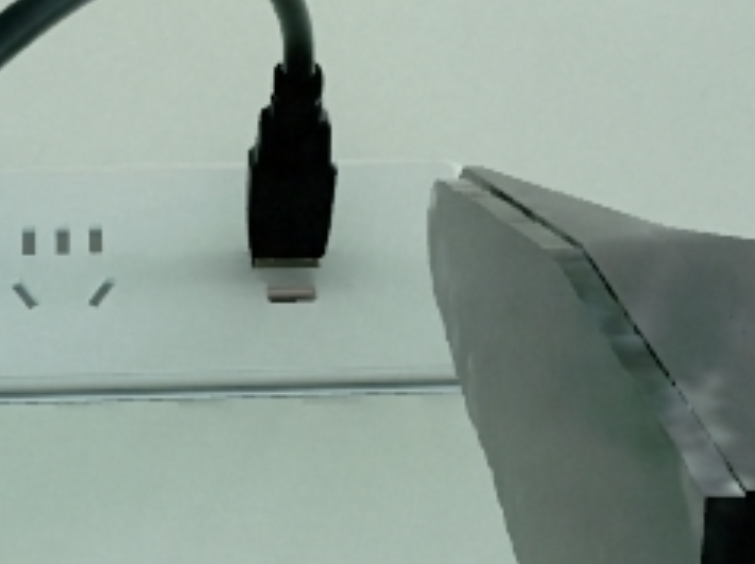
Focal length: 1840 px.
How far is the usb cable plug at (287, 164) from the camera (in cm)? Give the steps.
Actual size ≈ 1.6 cm
Edges: (249, 164), (337, 164)
Apparent size = 337 - 249 = 88 px
Distance = focal length × actual size / apparent size = 1840 × 1.6 / 88 = 33.5 cm
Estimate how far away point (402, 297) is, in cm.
33.8
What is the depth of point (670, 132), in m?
0.382
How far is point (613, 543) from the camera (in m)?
0.080
